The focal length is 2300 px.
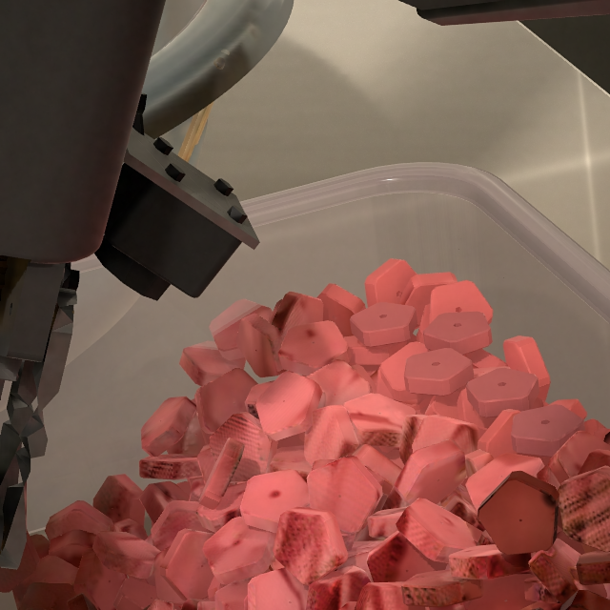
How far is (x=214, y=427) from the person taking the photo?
0.549m

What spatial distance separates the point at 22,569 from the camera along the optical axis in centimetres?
54.6

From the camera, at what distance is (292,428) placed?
0.528m

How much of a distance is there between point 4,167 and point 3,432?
0.074 metres

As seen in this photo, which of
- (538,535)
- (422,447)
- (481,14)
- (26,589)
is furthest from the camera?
(26,589)

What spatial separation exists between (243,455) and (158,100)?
9.4 cm

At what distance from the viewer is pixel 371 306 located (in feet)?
1.821

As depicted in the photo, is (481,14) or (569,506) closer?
(481,14)

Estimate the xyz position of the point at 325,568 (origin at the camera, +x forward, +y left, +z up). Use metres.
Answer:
(0.472, -0.004, -0.054)

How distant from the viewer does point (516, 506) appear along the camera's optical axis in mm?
442

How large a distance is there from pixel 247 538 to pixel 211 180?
0.081 metres

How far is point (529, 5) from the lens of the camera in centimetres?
27.5

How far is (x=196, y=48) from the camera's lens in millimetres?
594

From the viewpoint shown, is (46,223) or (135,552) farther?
(135,552)

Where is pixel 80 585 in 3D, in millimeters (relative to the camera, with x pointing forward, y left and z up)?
(537, 52, -65)

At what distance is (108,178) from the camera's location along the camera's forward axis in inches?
16.64
